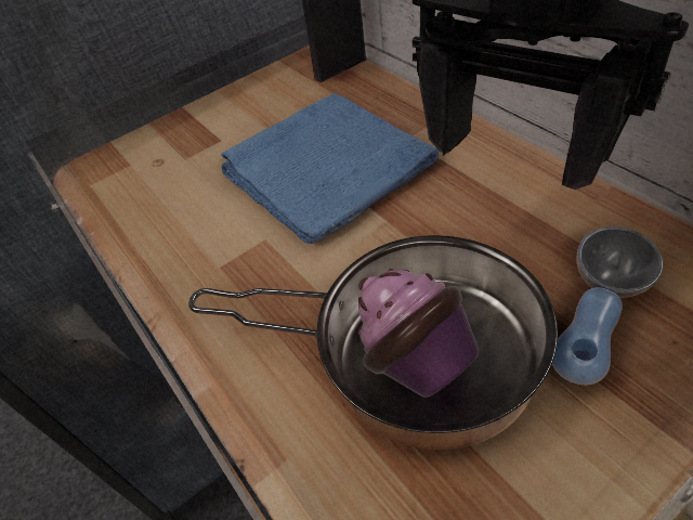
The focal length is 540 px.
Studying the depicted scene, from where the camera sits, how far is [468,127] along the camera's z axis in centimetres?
26.1

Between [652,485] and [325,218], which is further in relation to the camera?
[325,218]

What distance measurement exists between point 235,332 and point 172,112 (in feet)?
0.752

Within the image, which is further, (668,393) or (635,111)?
(668,393)

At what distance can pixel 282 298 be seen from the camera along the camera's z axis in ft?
0.937

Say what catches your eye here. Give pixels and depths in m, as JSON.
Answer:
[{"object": "blue folded cloth", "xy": [317, 161], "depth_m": 0.346}]

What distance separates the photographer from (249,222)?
32.9cm

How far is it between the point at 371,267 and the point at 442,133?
69 mm

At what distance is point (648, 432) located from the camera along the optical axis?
0.215 meters

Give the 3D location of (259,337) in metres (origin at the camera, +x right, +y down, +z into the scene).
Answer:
(-0.043, 0.039, 0.271)

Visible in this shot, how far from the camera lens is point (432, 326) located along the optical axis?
208mm

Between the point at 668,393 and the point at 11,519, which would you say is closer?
the point at 668,393

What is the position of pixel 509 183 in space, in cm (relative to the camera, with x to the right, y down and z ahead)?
(9.7, -4.5, 32.2)

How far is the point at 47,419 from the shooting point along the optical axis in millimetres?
563

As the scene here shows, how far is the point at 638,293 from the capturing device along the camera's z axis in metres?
0.243

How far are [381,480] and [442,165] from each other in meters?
0.199

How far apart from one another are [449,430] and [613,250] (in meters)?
0.135

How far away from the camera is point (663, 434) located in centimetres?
21.4
